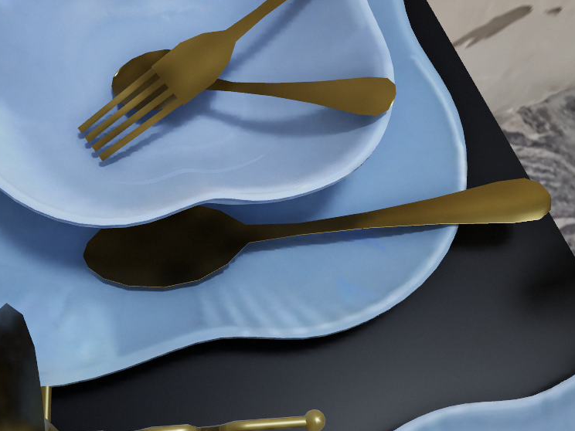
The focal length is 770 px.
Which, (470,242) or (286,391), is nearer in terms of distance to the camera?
(286,391)

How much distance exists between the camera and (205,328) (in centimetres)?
28.0

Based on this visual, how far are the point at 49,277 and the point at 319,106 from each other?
130 mm

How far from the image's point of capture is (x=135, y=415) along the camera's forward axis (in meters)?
0.286

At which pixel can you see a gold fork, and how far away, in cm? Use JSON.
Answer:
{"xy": [217, 49], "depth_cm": 31.7}

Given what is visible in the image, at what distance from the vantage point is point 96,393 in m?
0.287

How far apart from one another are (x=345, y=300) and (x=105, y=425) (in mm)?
101

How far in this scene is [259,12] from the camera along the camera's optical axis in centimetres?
31.8

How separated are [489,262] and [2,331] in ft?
0.900

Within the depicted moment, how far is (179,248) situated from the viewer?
0.305 metres

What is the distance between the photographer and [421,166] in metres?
0.333

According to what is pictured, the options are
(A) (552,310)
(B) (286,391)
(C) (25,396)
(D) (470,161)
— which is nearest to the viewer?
(C) (25,396)

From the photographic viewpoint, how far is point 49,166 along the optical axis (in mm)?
294

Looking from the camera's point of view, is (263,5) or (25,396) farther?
(263,5)

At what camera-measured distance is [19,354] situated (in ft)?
0.354

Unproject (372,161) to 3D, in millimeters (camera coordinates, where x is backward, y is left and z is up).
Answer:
(-341, -38, 24)

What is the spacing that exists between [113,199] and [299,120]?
0.087m

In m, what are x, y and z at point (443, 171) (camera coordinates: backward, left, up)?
(-0.327, -0.066, 0.019)
